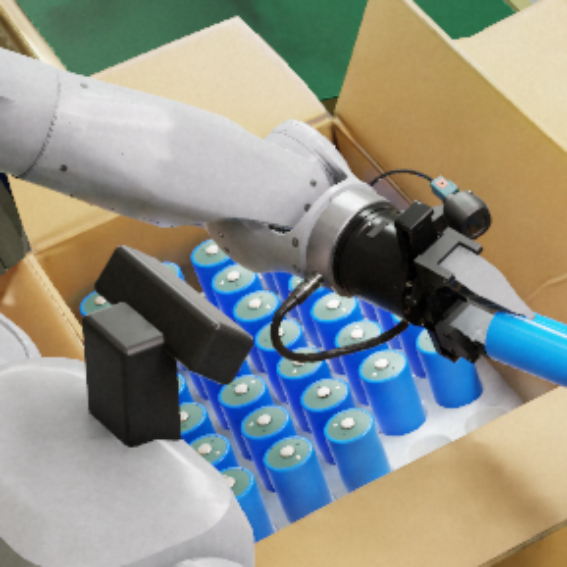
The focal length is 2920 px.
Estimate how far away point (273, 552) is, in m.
2.061
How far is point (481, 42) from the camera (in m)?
2.634
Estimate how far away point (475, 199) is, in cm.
207.3
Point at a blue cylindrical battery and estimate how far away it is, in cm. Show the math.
Position in the image: (395, 399)
Opposite edges: (377, 351), (406, 433)
Span in pixels = √((406 - 377)² + (433 - 351)²) = 87 px
Real span ≈ 6.9 cm
Distance from the camera = focal length · real span / span in pixels = 2920 · 6.9 / 87 = 231.6 cm
